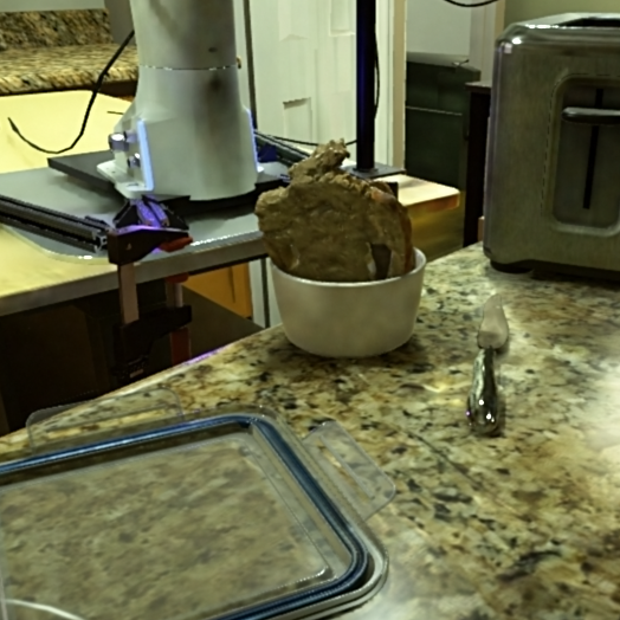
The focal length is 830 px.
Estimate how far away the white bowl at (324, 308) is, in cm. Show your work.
Real span ≈ 9.6 cm
Opposite edges: (279, 311), (421, 300)
Span in pixels = √((421 - 279)² + (311 - 300)²) = 142 px
Distance = focal length · real span / span in pixels = 830 · 9.6 / 142 = 56.1 cm
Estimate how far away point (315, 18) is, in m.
2.549
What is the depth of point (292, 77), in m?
2.535
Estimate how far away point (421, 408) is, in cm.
50.0
